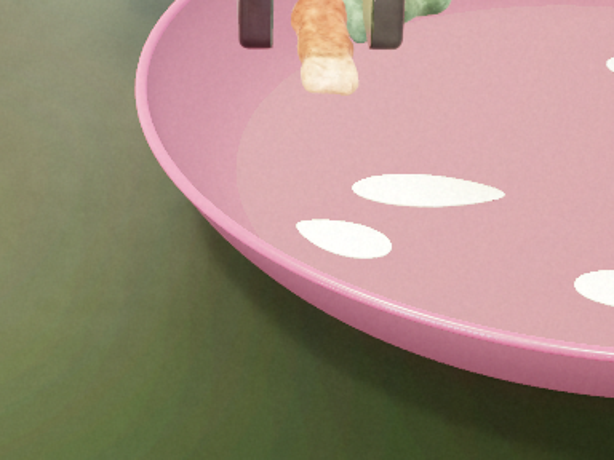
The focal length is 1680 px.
From the camera's viewpoint, is the spot at (107, 310) closer in than the orange sweet @ (317, 47)? Yes
Figure out whether the spot at (99, 53) or the spot at (448, 377) is nearer the camera. The spot at (448, 377)
In this picture, how far from the camera is the pumpkin seed @ (400, 194)? About 0.314 metres
